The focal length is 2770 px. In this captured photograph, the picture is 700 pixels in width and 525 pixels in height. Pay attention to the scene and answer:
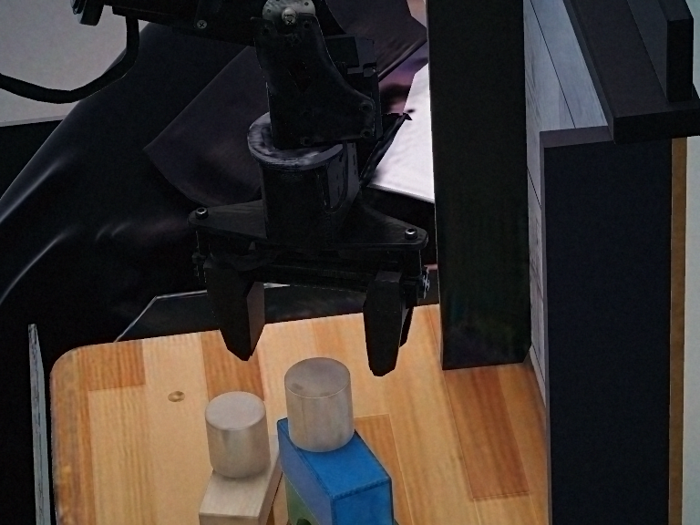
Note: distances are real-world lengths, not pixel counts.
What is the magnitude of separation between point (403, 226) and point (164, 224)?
45.8 centimetres

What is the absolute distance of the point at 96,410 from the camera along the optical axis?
4.631 feet

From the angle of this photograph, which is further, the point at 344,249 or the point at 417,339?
the point at 417,339

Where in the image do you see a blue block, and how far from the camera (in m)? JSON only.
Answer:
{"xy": [366, 496], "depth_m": 1.173}

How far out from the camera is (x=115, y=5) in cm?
107.0

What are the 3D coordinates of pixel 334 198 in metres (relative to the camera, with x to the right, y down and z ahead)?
(-0.006, -0.026, 1.128)

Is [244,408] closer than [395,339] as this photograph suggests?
No

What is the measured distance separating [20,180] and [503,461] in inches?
16.55

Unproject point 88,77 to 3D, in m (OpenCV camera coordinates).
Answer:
(-0.166, -0.118, 1.767)

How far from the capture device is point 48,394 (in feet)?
5.211

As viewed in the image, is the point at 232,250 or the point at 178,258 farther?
the point at 178,258

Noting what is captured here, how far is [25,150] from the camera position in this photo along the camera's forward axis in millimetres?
1709

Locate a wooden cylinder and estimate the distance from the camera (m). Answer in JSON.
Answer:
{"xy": [330, 416], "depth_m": 1.179}

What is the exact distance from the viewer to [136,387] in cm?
142.5

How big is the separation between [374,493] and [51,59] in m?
0.685

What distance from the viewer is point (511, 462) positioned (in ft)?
4.457

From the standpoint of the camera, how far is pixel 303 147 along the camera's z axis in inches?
43.45

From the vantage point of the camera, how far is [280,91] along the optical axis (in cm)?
108.0

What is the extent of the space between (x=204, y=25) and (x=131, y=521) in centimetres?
34.9
